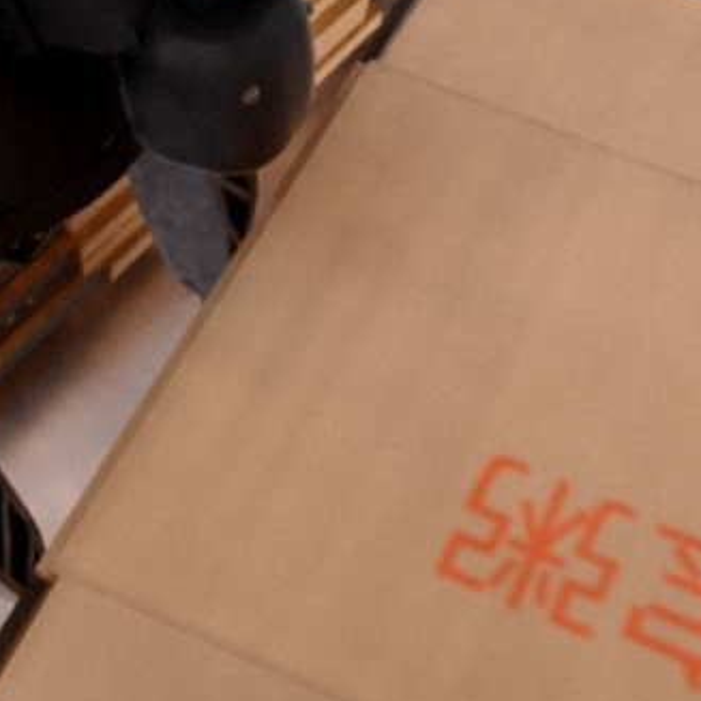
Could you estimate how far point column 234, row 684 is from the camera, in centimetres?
about 26.4 cm
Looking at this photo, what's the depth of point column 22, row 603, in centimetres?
about 27.2 cm
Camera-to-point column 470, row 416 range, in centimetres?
about 30.3 cm
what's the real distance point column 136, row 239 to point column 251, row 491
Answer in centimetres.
about 20.1 cm
